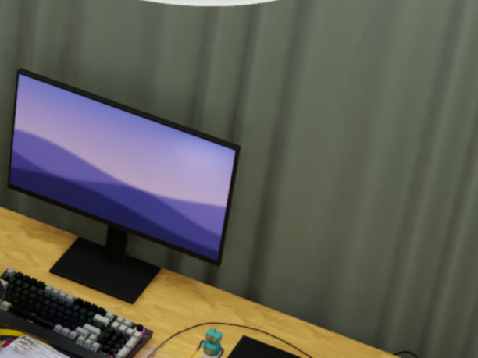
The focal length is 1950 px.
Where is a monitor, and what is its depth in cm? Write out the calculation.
Pixel: (181, 183)
Edge pixels: (9, 162), (225, 238)
Apparent span = sqrt((225 - 9)**2 + (238 - 162)**2) = 229 px
True span ~ 54.9 cm
Depth = focal length * true span / apparent span = 1950 * 54.9 / 229 = 467.5 cm
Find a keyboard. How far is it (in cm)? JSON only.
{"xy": [105, 341], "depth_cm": 432.4}
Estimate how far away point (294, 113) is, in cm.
430.6
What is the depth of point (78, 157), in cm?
445.0
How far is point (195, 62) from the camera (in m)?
4.394
